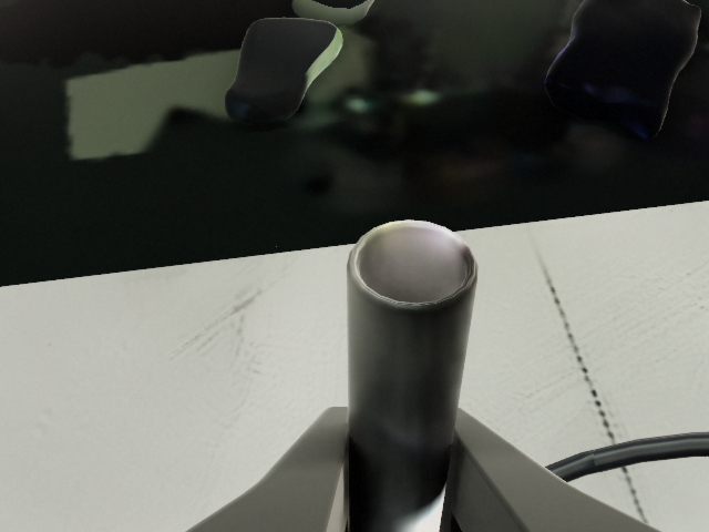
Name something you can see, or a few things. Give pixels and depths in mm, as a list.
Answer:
- black power cord [650,449]: 207 mm

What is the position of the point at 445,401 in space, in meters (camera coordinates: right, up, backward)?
(0.009, -0.013, -0.077)

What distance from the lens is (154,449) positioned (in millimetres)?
734

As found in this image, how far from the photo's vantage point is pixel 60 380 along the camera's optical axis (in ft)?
2.55

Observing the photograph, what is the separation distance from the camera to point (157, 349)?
80.2 centimetres

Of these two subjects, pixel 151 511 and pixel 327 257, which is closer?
pixel 151 511

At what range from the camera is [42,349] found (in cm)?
80.0

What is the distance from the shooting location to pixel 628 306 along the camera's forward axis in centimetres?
84.1

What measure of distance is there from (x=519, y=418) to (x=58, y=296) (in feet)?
1.63

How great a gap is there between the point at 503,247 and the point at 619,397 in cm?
21.2

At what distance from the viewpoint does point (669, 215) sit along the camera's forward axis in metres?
0.92

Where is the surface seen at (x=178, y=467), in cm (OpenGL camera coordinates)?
(-16.2, -18.6, -72.3)

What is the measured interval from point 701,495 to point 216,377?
46.9 centimetres

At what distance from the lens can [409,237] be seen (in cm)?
7.4

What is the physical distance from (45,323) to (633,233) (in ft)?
2.16

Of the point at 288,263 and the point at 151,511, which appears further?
the point at 288,263

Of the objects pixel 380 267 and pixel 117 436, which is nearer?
pixel 380 267

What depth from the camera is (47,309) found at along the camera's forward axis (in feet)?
2.73
